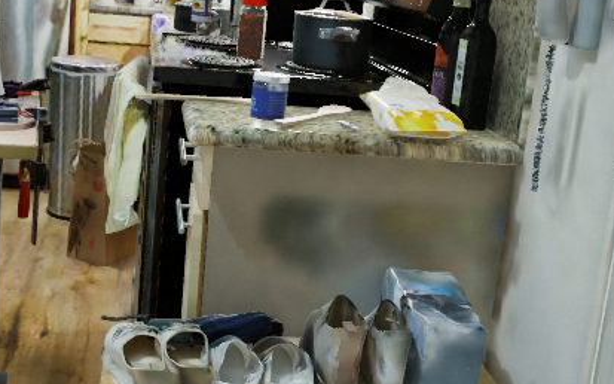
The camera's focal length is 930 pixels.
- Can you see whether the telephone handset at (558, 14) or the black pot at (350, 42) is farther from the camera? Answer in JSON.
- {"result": "black pot"}
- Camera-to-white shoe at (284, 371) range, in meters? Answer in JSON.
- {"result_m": 1.59}
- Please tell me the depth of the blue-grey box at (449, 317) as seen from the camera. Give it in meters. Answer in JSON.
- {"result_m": 1.53}
